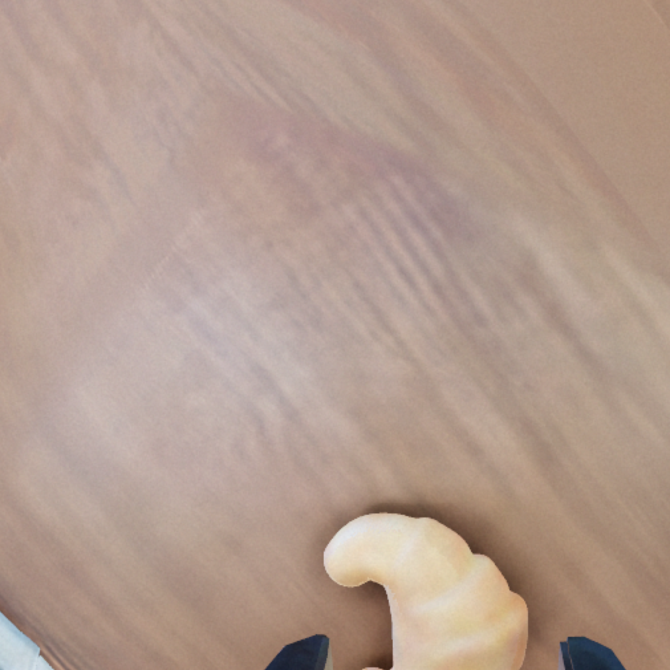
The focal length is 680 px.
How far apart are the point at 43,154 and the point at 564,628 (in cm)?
19.2

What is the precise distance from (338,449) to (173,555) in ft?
0.197

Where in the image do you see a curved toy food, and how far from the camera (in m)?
[462,665], 0.139 m

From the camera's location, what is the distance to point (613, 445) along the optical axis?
0.498ft

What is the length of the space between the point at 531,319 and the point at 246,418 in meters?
0.075

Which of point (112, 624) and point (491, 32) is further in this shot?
point (112, 624)

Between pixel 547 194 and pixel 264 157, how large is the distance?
6.8cm

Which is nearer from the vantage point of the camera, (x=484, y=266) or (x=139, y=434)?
(x=484, y=266)

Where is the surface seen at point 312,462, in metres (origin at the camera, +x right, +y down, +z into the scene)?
(-0.006, 0.032, 0.169)

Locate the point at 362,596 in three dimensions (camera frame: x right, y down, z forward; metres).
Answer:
(0.006, 0.069, 0.171)

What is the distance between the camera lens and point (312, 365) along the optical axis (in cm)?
16.5

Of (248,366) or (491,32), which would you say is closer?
(491,32)

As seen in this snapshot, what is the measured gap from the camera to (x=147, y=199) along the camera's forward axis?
0.170m

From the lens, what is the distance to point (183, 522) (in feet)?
0.588

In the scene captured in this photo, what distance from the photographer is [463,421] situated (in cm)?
15.9

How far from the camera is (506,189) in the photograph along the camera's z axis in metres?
0.150

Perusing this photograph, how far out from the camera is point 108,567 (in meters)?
0.187

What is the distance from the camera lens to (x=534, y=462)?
0.157m
